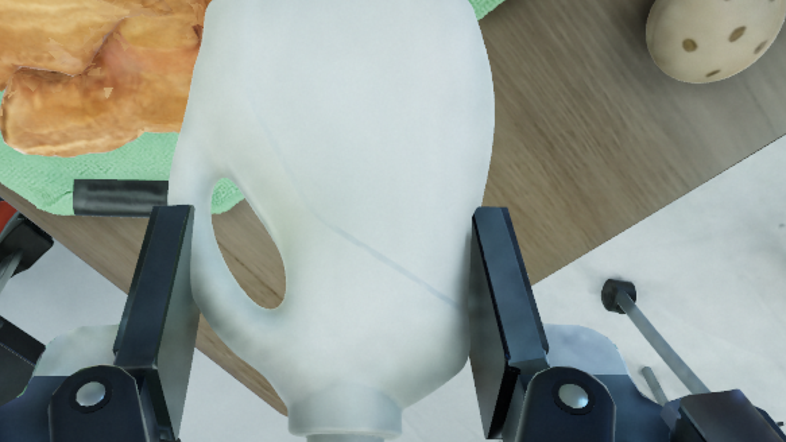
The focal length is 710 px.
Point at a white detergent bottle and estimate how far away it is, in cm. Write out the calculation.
Location: (399, 125)
Edge pixels: (194, 220), (470, 251)
Apparent size = √((470 - 194)² + (251 - 220)²) = 278 px
Physical size ≈ 5.2 cm
Distance = focal length × physical size / apparent size = 710 × 5.2 / 278 = 13.3 cm
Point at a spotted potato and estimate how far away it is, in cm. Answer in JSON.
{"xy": [751, 0], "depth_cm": 27.3}
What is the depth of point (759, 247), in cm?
125.8
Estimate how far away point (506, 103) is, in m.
0.325
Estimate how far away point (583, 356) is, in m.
0.109
